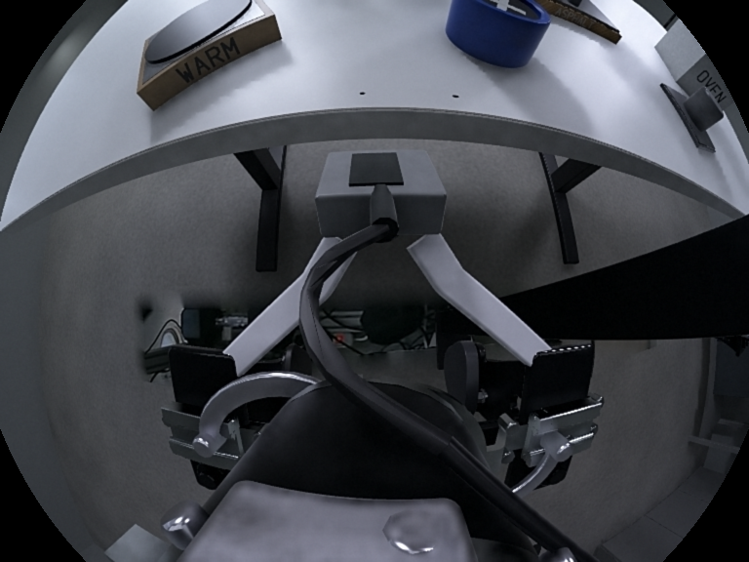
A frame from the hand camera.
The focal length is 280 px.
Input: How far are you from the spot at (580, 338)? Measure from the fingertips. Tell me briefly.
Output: Close to 186 millimeters.
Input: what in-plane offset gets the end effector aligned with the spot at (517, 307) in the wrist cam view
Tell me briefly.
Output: Needs 182 millimeters right and 22 millimeters up to point at the spot at (517, 307).
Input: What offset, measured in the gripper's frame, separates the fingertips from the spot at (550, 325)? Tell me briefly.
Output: It's 183 millimeters right, 9 millimeters up and 80 millimeters forward.
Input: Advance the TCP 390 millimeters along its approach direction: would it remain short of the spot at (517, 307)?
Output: No.
